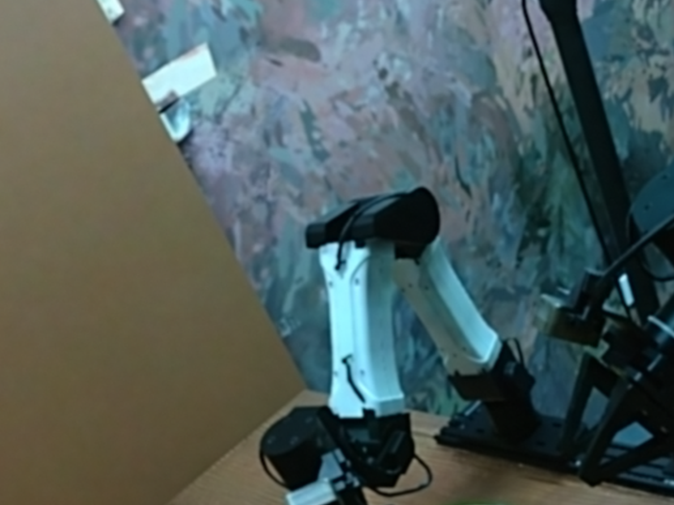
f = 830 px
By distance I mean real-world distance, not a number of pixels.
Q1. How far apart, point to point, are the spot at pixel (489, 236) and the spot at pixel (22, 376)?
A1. roughly 3.4 ft

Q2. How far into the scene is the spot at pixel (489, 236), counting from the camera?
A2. roughly 6.3 ft

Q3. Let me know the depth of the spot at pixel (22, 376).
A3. roughly 4.2 ft

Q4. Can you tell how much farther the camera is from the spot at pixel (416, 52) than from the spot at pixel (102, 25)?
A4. roughly 1.3 ft

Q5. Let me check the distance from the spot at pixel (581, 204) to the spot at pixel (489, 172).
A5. roughly 1.2 ft

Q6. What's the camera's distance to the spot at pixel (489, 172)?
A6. roughly 6.3 ft

